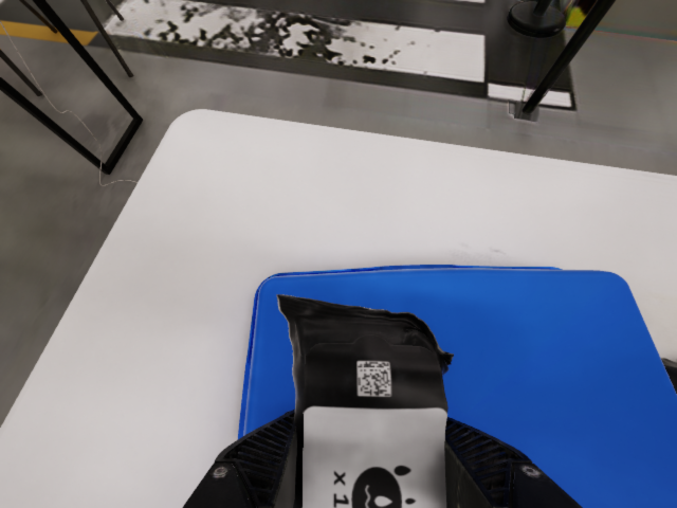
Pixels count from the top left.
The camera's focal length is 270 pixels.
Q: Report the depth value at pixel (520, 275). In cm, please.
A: 19.9 centimeters.
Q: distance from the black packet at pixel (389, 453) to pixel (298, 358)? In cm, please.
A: The distance is about 4.9 centimeters.
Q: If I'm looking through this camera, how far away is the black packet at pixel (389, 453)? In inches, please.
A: Roughly 4.0 inches.
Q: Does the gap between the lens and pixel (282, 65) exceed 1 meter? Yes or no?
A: Yes.
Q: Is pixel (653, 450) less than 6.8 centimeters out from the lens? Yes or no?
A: No.
